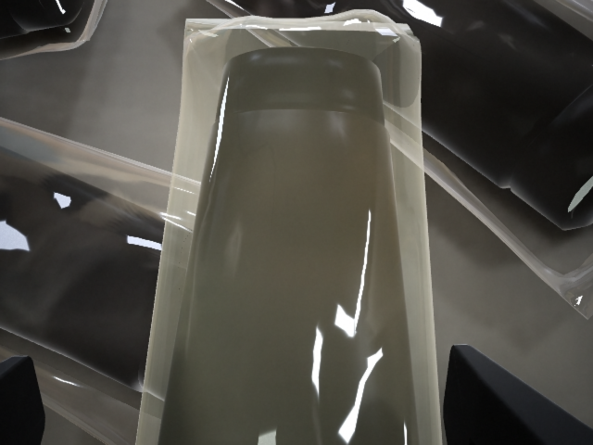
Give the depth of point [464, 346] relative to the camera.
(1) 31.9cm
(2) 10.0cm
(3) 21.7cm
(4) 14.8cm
2
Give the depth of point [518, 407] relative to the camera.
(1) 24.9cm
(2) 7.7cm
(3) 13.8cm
2
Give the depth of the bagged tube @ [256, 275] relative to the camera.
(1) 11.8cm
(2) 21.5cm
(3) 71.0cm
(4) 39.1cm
1
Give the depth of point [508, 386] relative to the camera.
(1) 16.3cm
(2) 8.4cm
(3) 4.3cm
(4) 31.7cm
2
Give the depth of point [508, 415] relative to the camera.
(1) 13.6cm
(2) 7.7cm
2
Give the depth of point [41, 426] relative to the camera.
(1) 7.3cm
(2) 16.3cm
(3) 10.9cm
3
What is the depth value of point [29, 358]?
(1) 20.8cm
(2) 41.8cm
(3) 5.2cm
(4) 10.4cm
4
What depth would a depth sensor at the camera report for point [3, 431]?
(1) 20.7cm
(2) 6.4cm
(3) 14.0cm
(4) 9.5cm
4
